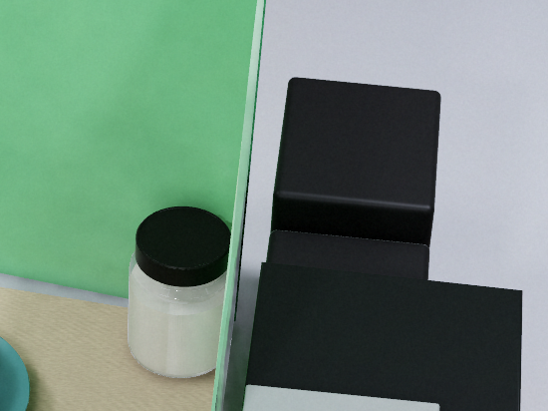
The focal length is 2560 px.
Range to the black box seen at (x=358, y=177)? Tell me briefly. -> About 2.63 m from the camera.
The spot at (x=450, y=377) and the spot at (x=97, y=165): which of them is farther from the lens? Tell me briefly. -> The spot at (x=97, y=165) is further away.
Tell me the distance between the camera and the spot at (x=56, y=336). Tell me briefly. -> 2.91 m or so.
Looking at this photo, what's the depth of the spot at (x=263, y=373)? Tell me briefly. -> That's 2.28 m.
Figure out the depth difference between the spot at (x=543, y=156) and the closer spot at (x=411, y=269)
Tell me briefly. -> The gap is 0.62 m.
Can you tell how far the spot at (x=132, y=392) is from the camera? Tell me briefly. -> I'd say 2.85 m.
